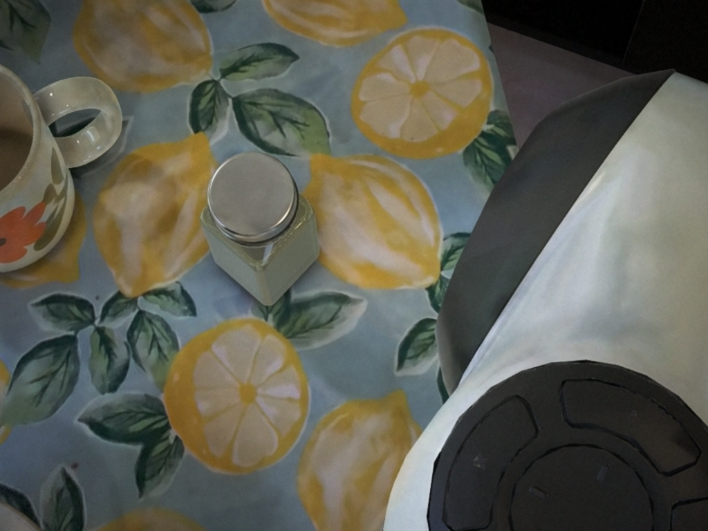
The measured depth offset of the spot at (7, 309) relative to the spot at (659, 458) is 19 in.
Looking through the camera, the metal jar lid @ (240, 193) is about 29 in away.
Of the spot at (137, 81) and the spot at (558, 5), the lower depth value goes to the spot at (137, 81).
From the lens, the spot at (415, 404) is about 32 in away.
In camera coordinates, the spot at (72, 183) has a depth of 33 in.
